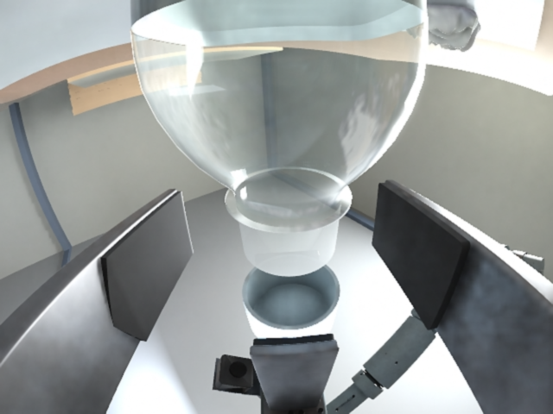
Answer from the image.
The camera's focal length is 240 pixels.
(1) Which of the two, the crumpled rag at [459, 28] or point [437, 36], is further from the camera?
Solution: I'd go with point [437, 36].
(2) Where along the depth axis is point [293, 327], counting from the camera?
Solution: Approximately 7.2 cm.
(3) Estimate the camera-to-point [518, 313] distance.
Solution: Somewhere near 2.4 cm.
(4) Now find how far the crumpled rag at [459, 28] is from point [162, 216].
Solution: Estimated: 39.8 cm.
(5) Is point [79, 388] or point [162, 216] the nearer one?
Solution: I'd say point [79, 388].
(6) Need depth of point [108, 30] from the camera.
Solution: It's roughly 24.4 cm from the lens.
